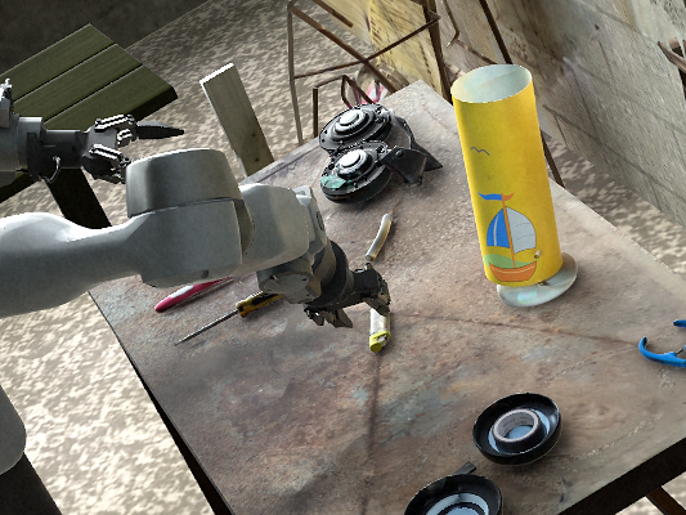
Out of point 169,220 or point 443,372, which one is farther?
point 443,372

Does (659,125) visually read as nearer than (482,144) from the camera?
No

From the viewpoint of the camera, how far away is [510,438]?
6.633 ft

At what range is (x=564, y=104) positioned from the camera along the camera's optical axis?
156.77 inches

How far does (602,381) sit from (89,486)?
75.46 inches

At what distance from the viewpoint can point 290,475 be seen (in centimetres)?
211.1

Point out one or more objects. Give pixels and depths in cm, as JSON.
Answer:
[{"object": "yellow cylinder", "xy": [509, 219], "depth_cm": 215.2}, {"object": "tape roll", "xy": [512, 420], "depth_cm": 202.6}, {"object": "lighter", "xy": [376, 319], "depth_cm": 228.1}, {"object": "translucent glue stick", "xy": [377, 241], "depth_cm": 243.1}, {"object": "yellow handled screwdriver", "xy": [256, 303], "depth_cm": 242.5}, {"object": "round black dish", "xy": [480, 439], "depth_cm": 201.8}]

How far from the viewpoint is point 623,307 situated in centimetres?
214.4

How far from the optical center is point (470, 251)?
2.352 m

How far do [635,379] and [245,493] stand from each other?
1.490 ft

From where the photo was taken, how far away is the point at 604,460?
194.9 cm

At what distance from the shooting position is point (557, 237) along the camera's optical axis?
2205mm

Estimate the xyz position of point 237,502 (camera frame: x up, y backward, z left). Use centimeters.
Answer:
(-27.5, -210.8, 11.8)

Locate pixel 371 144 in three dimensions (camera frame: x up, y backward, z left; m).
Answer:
(0.155, -2.589, -0.039)

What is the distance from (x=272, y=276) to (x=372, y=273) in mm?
285

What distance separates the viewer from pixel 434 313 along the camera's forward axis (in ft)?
7.436

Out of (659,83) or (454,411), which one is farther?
(659,83)

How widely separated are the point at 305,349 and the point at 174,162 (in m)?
0.773
